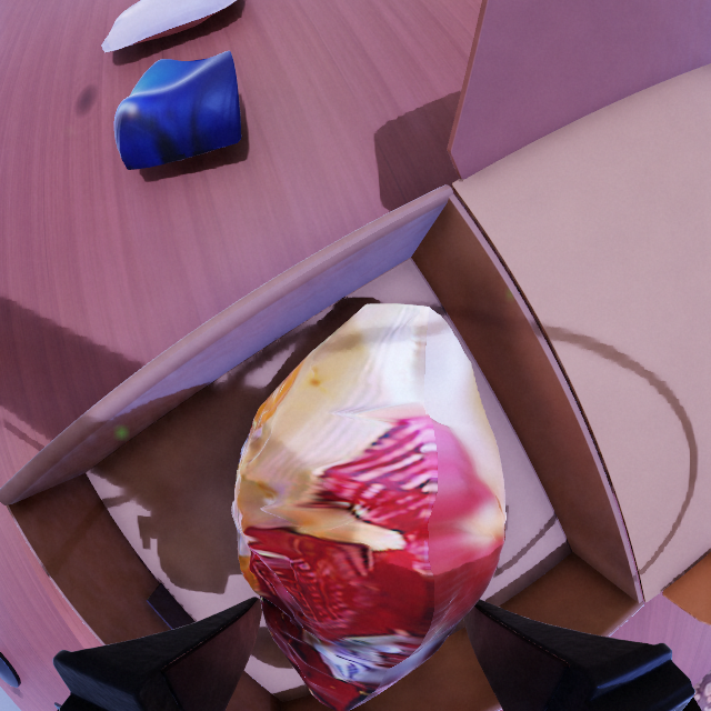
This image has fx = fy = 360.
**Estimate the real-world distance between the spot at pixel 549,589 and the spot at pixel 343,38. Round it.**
32 centimetres

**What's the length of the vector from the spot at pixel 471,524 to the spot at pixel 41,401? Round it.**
21 centimetres

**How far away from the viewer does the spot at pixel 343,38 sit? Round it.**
15 centimetres

